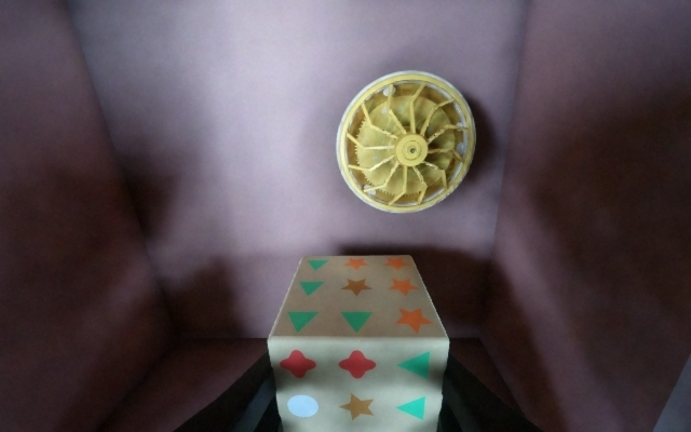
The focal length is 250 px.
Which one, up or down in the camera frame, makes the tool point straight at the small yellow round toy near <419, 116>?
To face the small yellow round toy near <419, 116> head-on, the arm should shift in its camera frame up.
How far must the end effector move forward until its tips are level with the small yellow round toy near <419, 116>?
The remaining forward travel before the fingers are even with the small yellow round toy near <419, 116> is 1.0 inches.
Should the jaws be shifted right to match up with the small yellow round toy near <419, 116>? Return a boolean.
true
